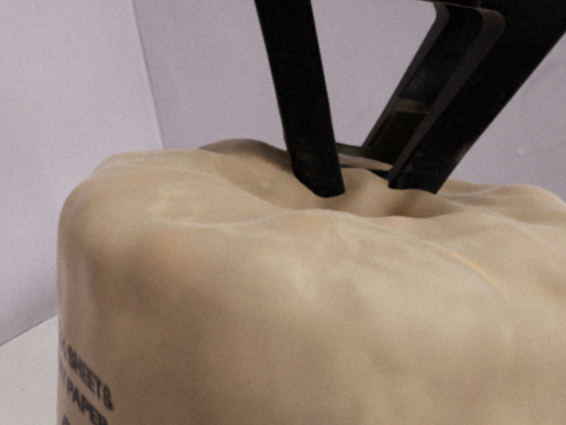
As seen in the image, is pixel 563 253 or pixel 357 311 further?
pixel 563 253

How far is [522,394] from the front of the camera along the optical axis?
0.10 metres

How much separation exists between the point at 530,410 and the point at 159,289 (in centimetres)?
5.2

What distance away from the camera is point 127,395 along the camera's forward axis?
11.1cm

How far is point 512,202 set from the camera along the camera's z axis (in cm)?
15.2

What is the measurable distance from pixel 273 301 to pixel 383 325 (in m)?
0.01

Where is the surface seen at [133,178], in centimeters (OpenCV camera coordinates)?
(-2.6, -0.6, 13.1)

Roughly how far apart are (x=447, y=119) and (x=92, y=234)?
2.90 inches

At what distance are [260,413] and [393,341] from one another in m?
0.02

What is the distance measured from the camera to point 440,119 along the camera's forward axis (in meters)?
0.15

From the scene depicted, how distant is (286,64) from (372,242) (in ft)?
0.17

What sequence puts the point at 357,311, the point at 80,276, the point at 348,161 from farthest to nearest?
the point at 348,161
the point at 80,276
the point at 357,311

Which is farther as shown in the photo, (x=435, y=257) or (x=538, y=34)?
(x=538, y=34)

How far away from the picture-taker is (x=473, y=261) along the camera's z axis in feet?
0.36

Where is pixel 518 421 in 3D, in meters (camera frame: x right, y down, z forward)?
(0.031, 0.027, 0.100)

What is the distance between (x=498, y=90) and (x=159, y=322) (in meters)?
0.08

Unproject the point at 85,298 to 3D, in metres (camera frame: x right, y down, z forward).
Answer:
(-0.031, 0.013, 0.119)

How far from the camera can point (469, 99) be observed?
148mm

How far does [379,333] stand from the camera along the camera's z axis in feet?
0.31

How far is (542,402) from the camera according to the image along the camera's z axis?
102mm

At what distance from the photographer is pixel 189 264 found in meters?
0.10

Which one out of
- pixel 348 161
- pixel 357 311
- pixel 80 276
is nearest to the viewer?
pixel 357 311

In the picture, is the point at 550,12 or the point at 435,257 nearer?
the point at 435,257
